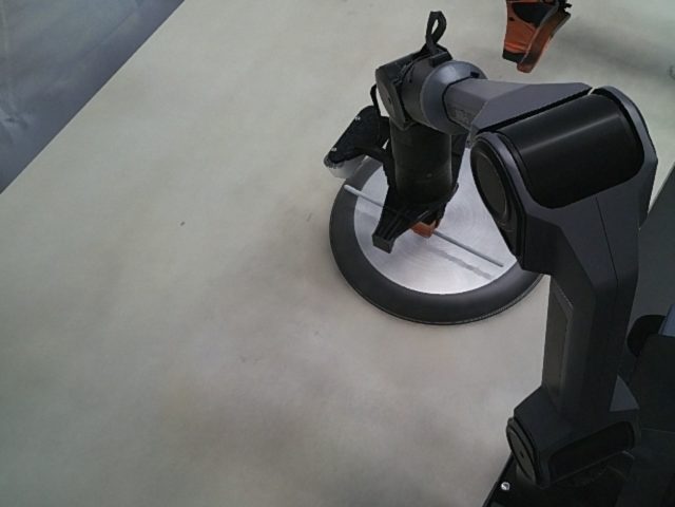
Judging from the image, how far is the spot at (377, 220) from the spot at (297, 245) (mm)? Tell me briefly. Just about 96 mm.
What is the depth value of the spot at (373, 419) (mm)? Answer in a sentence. It's 909 mm away.
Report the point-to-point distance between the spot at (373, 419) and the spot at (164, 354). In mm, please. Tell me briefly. About 243 mm.
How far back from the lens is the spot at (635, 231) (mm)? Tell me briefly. About 534 mm.
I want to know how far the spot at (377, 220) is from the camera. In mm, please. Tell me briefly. Depth: 1011 mm.
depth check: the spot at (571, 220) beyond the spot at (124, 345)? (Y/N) N
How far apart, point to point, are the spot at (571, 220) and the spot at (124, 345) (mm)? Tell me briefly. Roughly 604 mm in a straight line.
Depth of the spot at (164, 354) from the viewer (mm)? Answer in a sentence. Its depth is about 971 mm.
